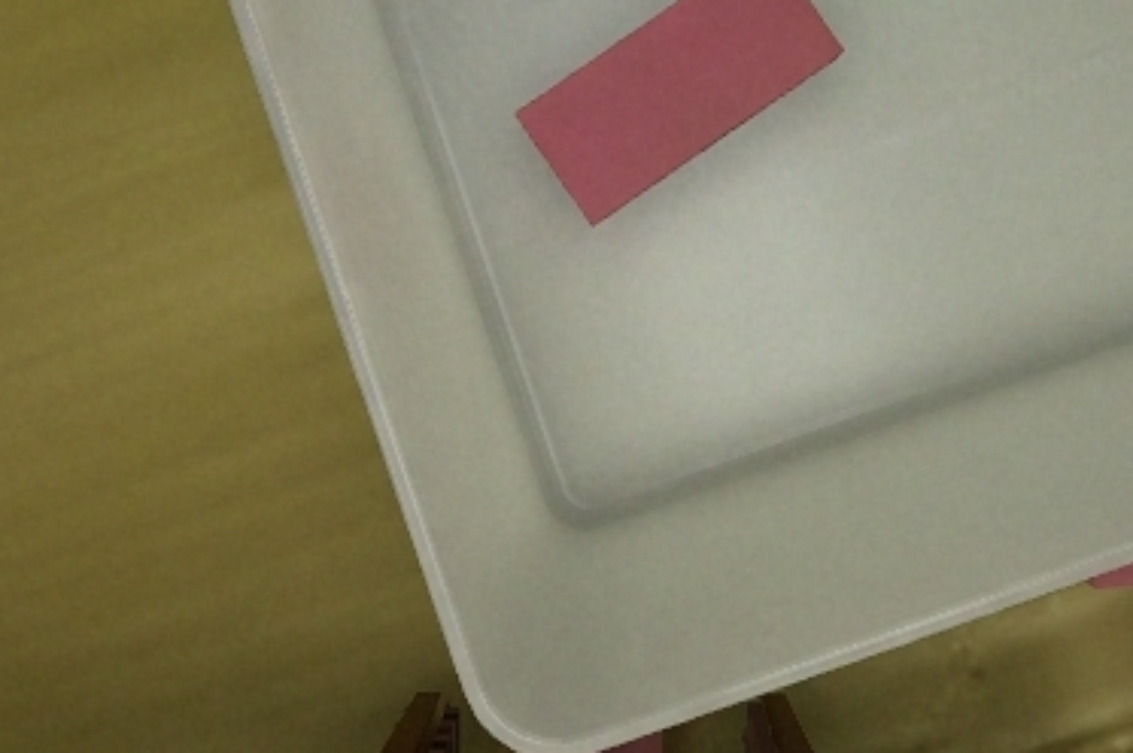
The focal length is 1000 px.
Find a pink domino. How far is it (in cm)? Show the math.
Pixel: (727, 22)
Edges: (641, 26), (718, 139)
Apparent span = √((718 - 641)² + (139 - 26)²) = 137 px
Real span ≈ 2.0 cm
Distance = focal length × real span / apparent span = 1000 × 2.0 / 137 = 14.6 cm
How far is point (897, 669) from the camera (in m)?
0.15
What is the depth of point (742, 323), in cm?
15.4
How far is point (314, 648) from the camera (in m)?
0.15
